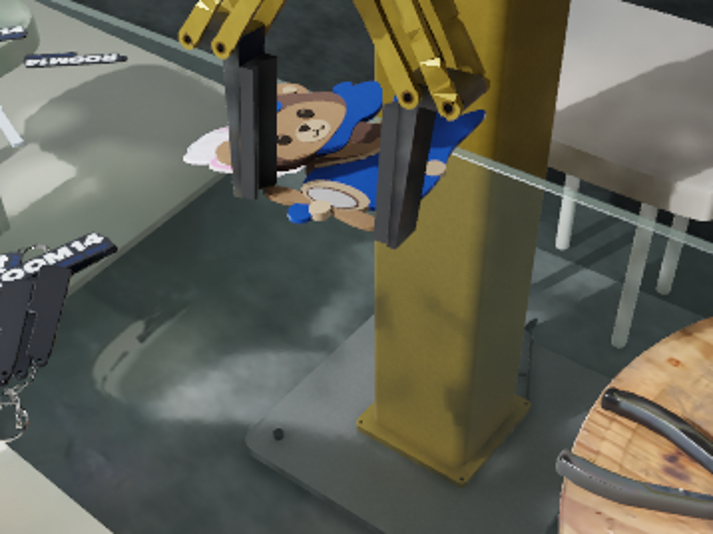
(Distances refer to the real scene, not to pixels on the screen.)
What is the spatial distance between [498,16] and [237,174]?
0.574 meters

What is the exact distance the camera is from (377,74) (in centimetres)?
113.0

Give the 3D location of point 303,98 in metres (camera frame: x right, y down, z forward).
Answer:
(-0.029, -0.093, 0.567)

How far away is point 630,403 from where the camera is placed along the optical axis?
1.743 ft

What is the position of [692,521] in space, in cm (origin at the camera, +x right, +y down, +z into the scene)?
(16.2, 12.3, 49.0)

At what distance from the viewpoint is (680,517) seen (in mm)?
492

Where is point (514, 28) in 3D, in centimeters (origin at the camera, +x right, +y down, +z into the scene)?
(15.5, -23.3, 102.2)

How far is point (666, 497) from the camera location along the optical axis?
0.485 meters

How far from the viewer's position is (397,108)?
1.425 feet

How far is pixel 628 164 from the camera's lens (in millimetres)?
1350

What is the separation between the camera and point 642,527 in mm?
487

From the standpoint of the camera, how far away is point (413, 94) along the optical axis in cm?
42.0

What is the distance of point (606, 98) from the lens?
1.470 metres
